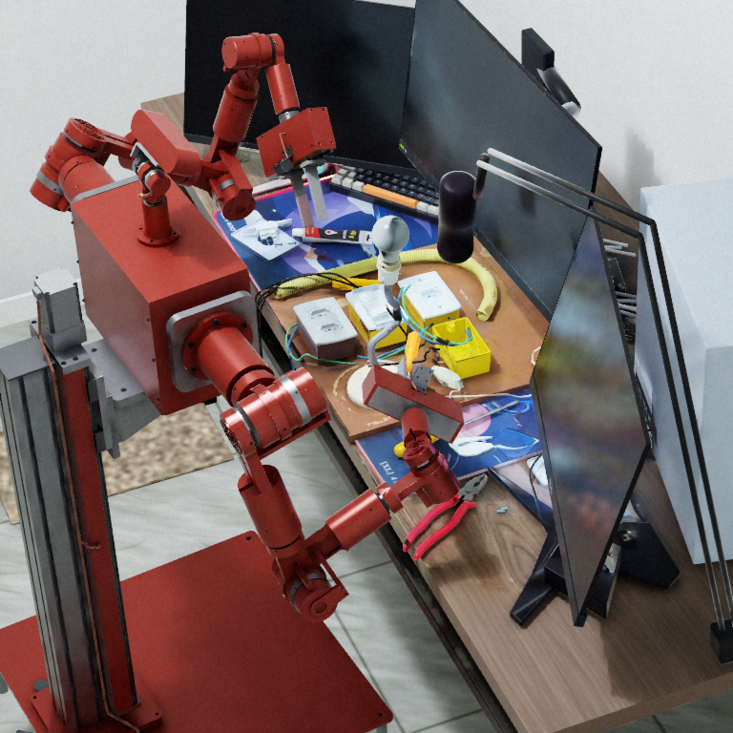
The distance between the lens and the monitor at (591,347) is 3.8 m.
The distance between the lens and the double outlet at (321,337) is 4.3 m.
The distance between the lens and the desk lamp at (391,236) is 4.0 m.
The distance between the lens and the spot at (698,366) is 3.7 m.
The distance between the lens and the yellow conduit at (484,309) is 4.4 m.
